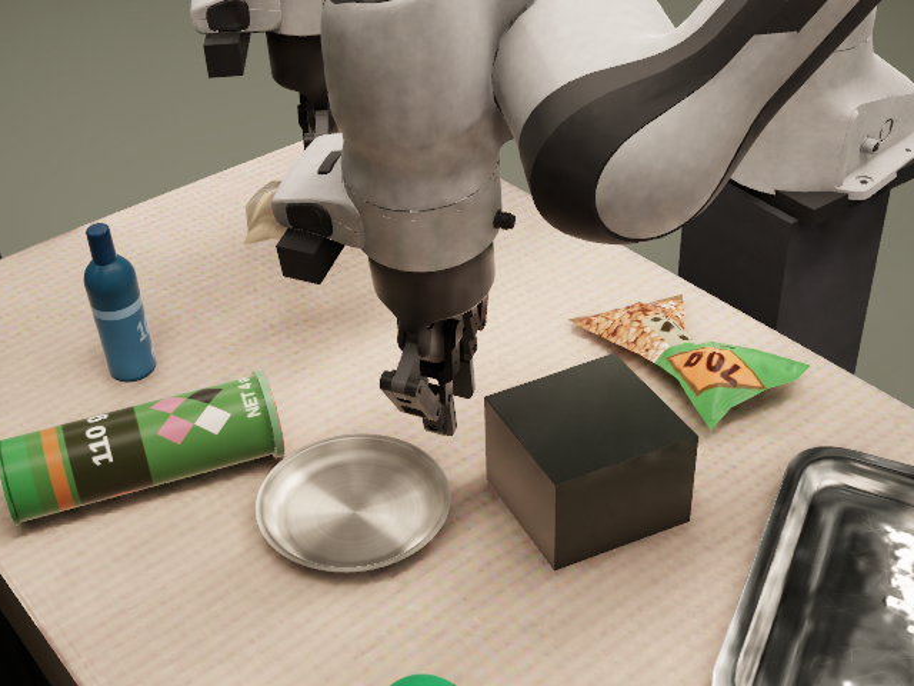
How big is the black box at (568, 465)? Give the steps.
True size: about 14.8 cm
Edges: (495, 492), (685, 423)
Apparent size = sqrt((685 - 495)^2 + (492 - 423)^2) = 202 px
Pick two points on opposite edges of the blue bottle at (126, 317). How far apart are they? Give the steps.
True size: about 4.2 cm
Edges: (95, 325), (145, 313)
Apparent size = sqrt((145 - 95)^2 + (325 - 313)^2) = 51 px
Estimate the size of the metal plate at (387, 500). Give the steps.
True size: about 14.3 cm
Edges: (255, 502), (450, 502)
Apparent size = 450 - 255 = 195 px
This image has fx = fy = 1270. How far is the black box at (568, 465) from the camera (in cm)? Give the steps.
Depth = focal length * true size / apparent size = 1270 * 14.8 / 202 = 93.0 cm
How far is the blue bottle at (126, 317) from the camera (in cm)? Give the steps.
Depth = focal length * true size / apparent size = 1270 * 4.2 / 51 = 104.6 cm
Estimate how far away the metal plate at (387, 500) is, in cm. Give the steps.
Depth = focal length * true size / apparent size = 1270 * 14.3 / 195 = 93.1 cm
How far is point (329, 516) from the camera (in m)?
0.934
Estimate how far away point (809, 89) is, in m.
1.161
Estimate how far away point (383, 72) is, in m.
0.616
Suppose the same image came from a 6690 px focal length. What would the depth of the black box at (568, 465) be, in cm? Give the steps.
Depth = focal length * true size / apparent size = 6690 * 14.8 / 202 = 490.2 cm
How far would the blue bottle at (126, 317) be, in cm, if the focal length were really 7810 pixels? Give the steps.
Depth = focal length * true size / apparent size = 7810 * 4.2 / 51 = 643.2 cm
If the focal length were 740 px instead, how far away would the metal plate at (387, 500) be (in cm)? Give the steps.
Depth = focal length * true size / apparent size = 740 * 14.3 / 195 = 54.3 cm
